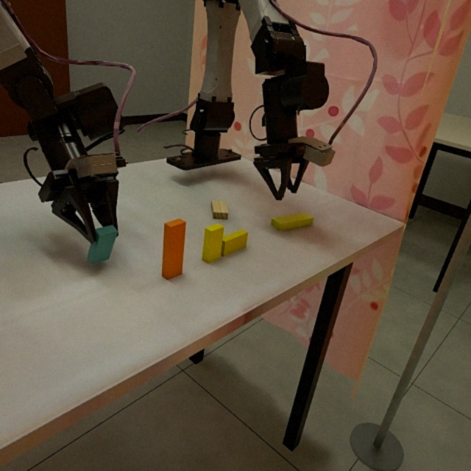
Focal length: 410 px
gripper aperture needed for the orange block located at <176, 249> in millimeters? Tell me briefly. The breadth of the orange block located at <176, 249> is about 32 millimeters.
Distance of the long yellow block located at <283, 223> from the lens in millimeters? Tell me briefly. The long yellow block located at <283, 223> lies at roughly 807 millimeters from the camera.
